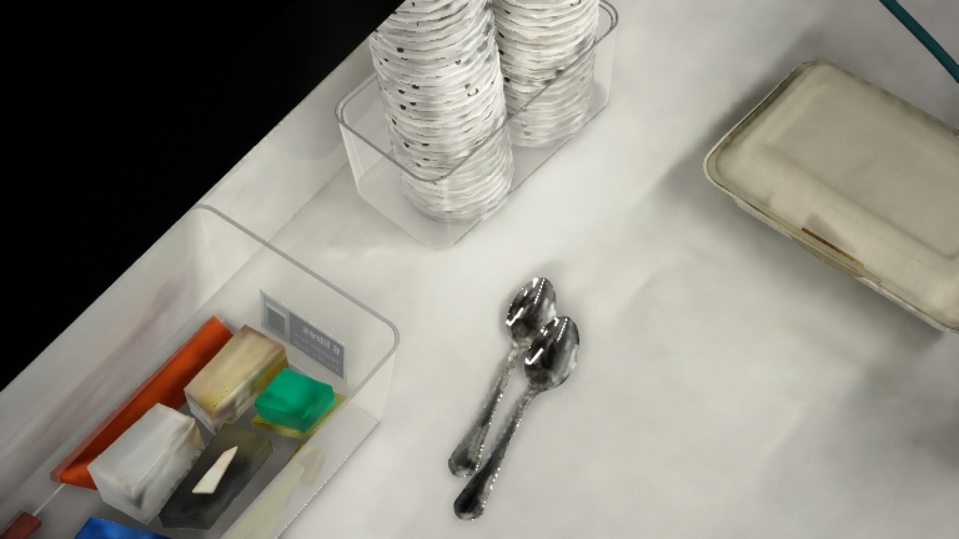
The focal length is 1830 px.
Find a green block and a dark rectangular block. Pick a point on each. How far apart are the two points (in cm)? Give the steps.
Green block: pixel (286, 396), depth ≈ 128.6 cm
Dark rectangular block: pixel (250, 459), depth ≈ 127.7 cm
Gap across the image ≈ 5.0 cm
Depth gap = 128.6 − 127.7 = 0.9 cm
Distance = √(gap across the image² + depth gap²) = √(5.0² + 0.9²) = 5.1 cm
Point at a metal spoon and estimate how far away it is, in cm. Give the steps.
Location: (538, 300)
Edge pixels: (450, 471), (548, 280)
Size in pixels = √((548 − 450)² + (471 − 280)²) = 215 px
Actual size ≈ 16.3 cm
Distance = focal length × actual size ÷ size in pixels = 1830 × 16.3 ÷ 215 = 138.7 cm
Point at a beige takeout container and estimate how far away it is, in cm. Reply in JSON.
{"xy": [864, 201], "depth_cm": 131.2}
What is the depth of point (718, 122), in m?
1.448
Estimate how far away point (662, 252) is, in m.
1.383
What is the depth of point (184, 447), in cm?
126.6
